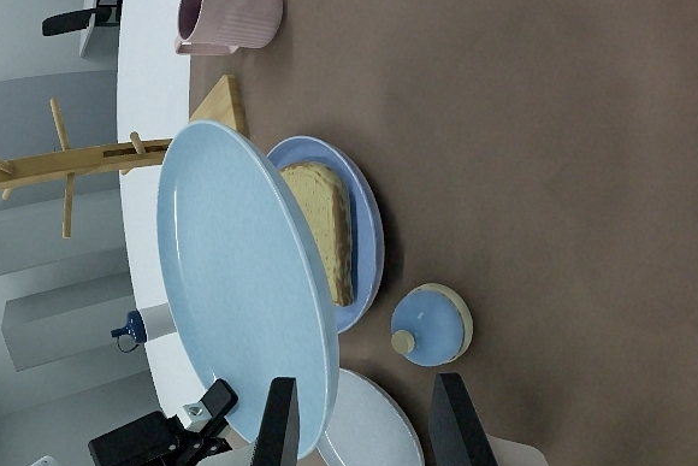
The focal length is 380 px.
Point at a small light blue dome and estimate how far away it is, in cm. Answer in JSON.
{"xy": [431, 337], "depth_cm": 25.9}
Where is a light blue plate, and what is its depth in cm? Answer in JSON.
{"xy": [225, 199], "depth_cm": 18.4}
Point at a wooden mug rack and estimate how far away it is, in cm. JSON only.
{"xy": [135, 154], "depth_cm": 42.1}
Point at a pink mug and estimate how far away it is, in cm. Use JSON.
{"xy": [254, 18], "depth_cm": 33.4}
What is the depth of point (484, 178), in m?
0.240
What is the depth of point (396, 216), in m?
0.306
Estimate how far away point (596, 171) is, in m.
0.182
